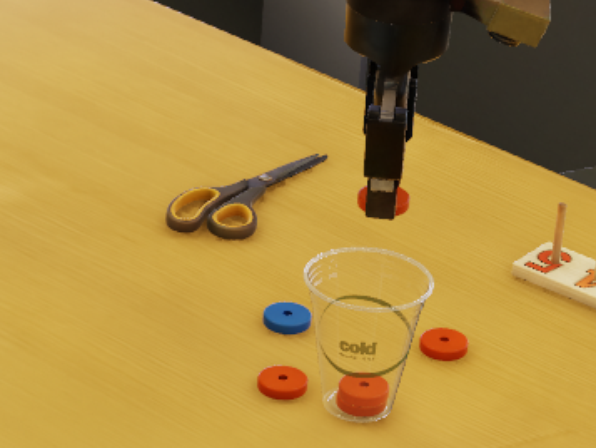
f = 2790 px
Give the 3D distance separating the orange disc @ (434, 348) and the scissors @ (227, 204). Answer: 0.27 m
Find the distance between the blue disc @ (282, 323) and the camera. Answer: 2.16 m
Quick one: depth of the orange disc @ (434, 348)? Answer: 2.15 m
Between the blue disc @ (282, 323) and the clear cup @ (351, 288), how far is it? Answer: 0.10 m
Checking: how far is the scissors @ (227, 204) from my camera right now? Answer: 2.33 m
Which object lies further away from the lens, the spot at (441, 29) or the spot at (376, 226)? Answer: the spot at (376, 226)
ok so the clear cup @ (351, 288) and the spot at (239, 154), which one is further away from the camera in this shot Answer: the spot at (239, 154)
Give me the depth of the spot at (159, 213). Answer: 2.33 m
